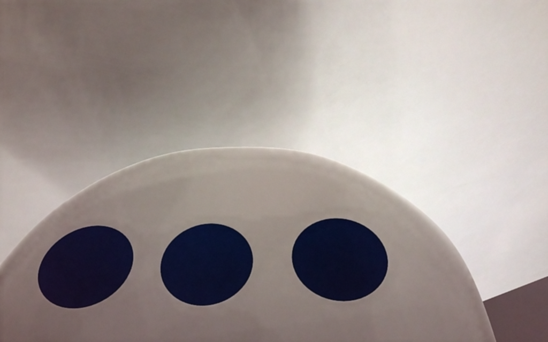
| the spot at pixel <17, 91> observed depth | 13.5 cm |
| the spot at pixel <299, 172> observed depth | 8.8 cm |
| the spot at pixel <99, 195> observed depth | 8.5 cm |
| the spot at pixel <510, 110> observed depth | 22.9 cm |
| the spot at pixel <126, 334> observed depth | 6.8 cm |
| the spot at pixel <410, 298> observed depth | 7.1 cm |
